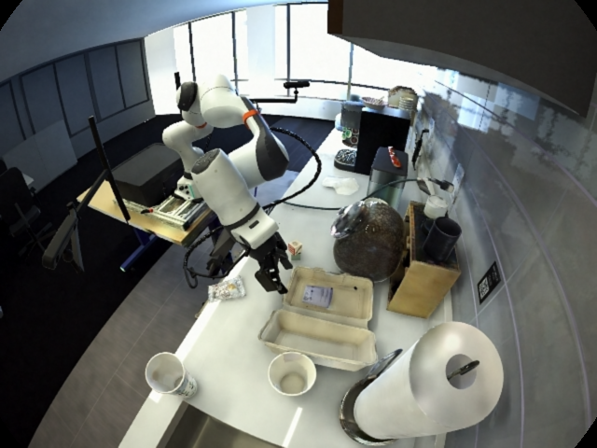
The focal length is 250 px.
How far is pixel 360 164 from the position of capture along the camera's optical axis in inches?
46.15

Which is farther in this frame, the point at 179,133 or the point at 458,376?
the point at 179,133

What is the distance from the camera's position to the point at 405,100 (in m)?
1.28

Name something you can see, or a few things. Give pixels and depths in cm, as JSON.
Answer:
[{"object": "packet", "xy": [228, 287], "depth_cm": 66.4}, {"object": "takeaway food container", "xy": [318, 339], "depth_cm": 54.7}, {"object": "paper towel roll", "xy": [392, 404], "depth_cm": 22.8}, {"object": "dark speckled container", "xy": [362, 251], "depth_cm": 62.8}, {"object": "black coffee maker", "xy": [373, 124], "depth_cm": 102.3}]

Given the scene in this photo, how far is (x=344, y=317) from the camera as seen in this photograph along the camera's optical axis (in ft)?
1.87

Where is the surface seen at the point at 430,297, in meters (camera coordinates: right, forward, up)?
(0.330, 0.534, -0.183)

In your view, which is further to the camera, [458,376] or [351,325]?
[351,325]

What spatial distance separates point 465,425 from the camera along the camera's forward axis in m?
0.15

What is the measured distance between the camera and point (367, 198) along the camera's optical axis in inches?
33.66

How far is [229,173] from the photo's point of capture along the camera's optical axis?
0.42 m

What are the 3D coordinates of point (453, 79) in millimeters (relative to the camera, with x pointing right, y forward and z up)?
(621, 722, 576)

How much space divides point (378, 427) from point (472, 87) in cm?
88.4

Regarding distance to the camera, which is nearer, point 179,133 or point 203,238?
point 203,238

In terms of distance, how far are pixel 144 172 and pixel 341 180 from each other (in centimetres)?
102.2

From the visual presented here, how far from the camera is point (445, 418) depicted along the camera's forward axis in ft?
0.52

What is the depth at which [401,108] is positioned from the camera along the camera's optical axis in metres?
1.32

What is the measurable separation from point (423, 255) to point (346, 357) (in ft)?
0.95

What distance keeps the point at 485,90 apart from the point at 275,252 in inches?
27.58
